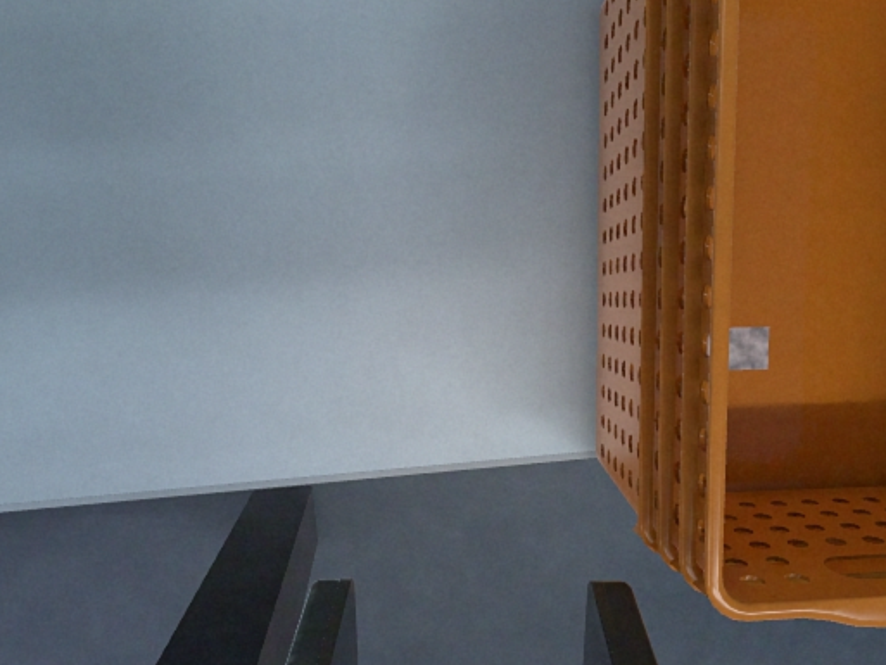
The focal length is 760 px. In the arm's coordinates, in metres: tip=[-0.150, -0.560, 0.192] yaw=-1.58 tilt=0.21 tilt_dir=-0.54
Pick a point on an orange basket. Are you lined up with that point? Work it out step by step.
Orange basket: pixel (615, 242)
Where the gripper would land: (408, 377)
Error right in the image: about 0.099 m
Error up in the image: about 0.071 m
Image right, in the arm's axes = (cos(yaw), sin(yaw)) = (cos(-1.58), sin(-1.58)) = (-0.009, -1.000)
Image up, in the arm's axes = (-sin(yaw), cos(yaw)) = (1.000, -0.009)
Move = error right * image right + error up * image up = 0.099 * (-0.009, -1.000) + 0.071 * (1.000, -0.009) = (0.070, -0.100) m
Target = tip + move = (-0.150, -0.560) + (0.070, -0.100) = (-0.080, -0.660) m
Length of the move = sqrt(0.070^2 + (-0.100)^2) = 0.122 m
Lined up (within 0.02 m)? 0.122 >= 0.02, so no
